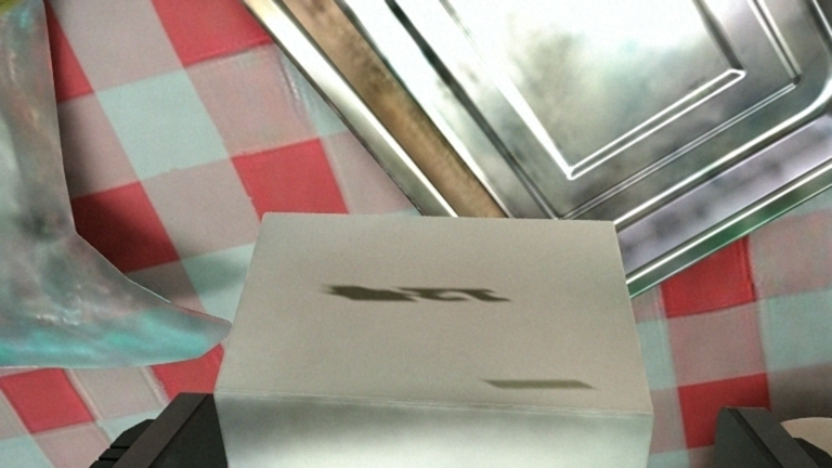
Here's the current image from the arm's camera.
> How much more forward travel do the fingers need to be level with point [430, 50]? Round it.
0.17 metres.
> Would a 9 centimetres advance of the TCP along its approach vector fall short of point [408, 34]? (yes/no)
Yes.
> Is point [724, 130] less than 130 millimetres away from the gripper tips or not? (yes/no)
No.
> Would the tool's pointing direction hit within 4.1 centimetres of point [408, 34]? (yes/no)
No.
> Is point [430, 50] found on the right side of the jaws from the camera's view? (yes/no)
No.
